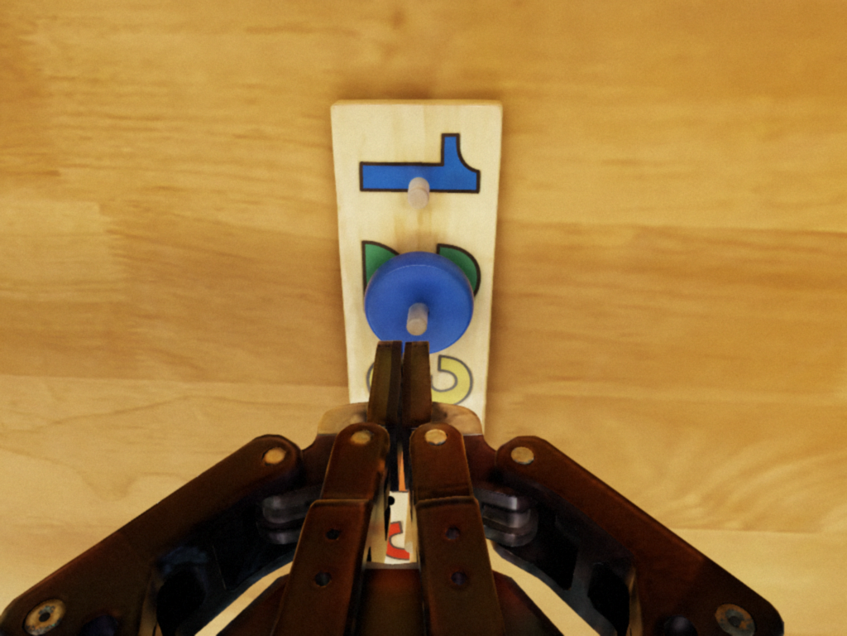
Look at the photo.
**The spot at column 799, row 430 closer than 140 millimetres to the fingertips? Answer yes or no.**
no

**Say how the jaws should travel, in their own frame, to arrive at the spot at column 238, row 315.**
Shift 6.6 centimetres left, 1.8 centimetres down and 6.2 centimetres forward.

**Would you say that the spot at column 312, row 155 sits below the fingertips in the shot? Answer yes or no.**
No.

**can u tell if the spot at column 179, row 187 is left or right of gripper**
From what I can see, left.

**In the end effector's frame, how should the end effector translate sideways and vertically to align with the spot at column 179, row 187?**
You'd move 7.9 centimetres left and 3.4 centimetres up.

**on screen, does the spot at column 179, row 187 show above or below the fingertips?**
In the picture, the spot at column 179, row 187 is above the fingertips.

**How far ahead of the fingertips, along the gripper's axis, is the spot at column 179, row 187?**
6.2 centimetres along the approach axis.

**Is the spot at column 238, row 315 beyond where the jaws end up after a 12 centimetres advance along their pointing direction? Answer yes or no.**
no

